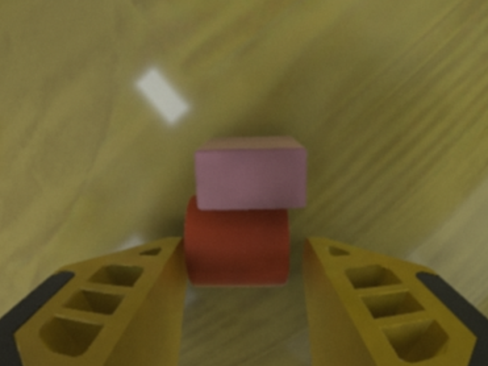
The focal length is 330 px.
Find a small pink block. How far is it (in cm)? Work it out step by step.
Location: (268, 170)
Endpoints: (194, 174), (306, 171)
Span in the image = sqrt((306 - 194)**2 + (174 - 171)**2) = 112 px
Physical span ~ 2.8 cm
Distance from the camera = focal length * physical span / span in the image = 330 * 2.8 / 112 = 8.2 cm
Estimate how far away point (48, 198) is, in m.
0.113
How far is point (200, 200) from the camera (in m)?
0.082
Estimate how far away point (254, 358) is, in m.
0.124
